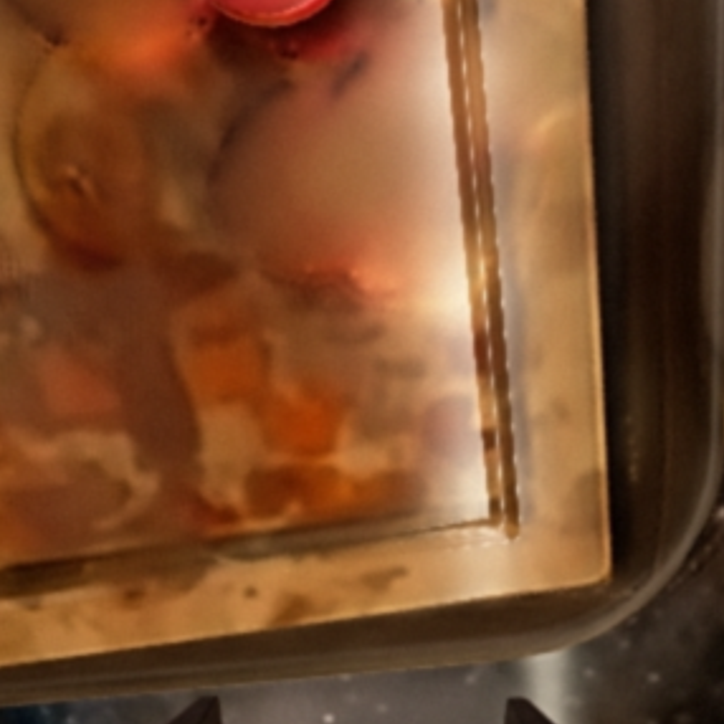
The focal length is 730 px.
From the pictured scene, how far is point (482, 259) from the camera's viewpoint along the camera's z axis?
7.01 inches

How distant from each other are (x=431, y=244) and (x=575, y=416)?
5.5cm

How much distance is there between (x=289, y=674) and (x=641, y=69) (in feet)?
0.599

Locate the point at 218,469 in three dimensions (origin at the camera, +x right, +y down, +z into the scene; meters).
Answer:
(-0.036, 0.028, 0.180)

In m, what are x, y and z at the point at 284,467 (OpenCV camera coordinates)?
(-0.019, 0.028, 0.180)

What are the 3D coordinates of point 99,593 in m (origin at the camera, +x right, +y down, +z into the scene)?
(-0.068, 0.061, 0.182)

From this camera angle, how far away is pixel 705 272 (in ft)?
0.606

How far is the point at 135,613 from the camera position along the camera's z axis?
18.2 cm

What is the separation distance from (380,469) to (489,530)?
3.3cm

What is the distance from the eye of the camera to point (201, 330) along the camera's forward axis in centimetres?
17.7

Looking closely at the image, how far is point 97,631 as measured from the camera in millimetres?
182

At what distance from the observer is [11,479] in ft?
0.587

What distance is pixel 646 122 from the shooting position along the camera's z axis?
193mm

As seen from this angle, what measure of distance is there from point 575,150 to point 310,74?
0.061m

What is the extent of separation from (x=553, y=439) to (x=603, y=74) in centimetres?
9.1

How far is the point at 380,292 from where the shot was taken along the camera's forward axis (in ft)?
0.581

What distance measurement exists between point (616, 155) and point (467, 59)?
1.96 inches

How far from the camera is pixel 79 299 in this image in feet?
0.577
